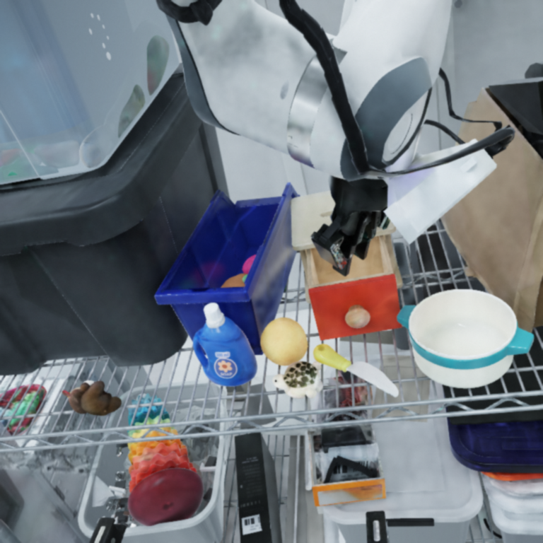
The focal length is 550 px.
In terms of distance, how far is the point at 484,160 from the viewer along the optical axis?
53.7 cm

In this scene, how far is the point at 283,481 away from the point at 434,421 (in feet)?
1.671

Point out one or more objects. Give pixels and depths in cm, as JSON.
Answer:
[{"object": "rainbow toy", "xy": [158, 464], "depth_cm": 112.4}, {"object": "long black carton", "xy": [250, 489], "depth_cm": 115.3}, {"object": "white pot", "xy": [469, 336], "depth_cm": 72.4}, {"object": "blue detergent bottle", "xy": [240, 368], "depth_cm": 72.2}]

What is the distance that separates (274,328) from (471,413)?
265mm

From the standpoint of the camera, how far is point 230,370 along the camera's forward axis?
2.367ft

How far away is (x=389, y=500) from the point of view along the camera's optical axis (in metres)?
1.013

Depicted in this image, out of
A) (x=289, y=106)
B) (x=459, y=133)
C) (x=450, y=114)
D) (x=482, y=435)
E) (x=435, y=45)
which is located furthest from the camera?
(x=482, y=435)

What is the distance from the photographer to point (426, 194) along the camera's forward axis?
1.637 ft

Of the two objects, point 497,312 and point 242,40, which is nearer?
point 242,40

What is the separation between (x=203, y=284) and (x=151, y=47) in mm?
387

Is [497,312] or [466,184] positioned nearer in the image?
[466,184]

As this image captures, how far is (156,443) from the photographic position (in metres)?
1.165

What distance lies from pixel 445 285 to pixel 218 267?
65.0 centimetres

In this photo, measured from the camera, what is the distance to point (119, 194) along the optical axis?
63.4 centimetres

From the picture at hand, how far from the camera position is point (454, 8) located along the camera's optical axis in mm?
1363

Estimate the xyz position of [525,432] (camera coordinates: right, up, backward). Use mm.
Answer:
(461, -292, -996)

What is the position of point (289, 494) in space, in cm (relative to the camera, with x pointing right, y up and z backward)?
(4.0, -49.8, -122.5)

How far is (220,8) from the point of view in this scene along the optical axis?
36.1 centimetres
